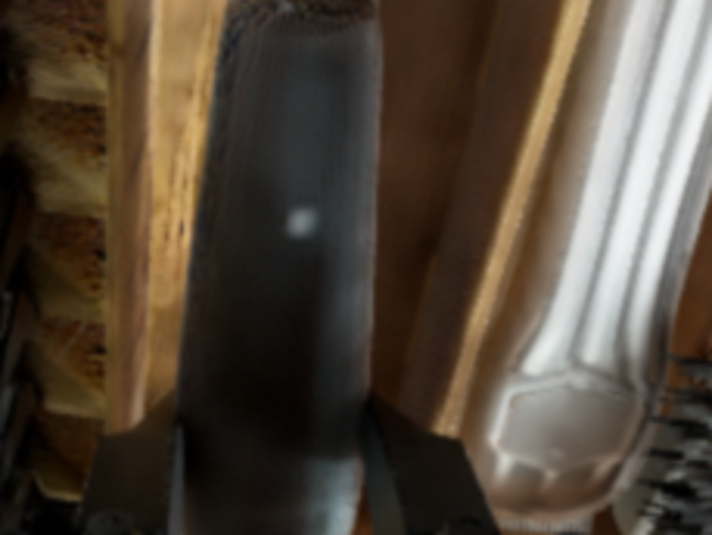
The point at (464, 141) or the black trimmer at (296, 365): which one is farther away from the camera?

point at (464, 141)

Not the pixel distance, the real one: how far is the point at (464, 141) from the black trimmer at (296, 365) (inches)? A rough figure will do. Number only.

4

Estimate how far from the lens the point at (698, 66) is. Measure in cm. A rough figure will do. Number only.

20

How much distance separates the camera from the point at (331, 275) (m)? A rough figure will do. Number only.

0.16

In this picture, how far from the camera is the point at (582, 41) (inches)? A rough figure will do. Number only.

8

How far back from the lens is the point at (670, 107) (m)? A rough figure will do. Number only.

0.21

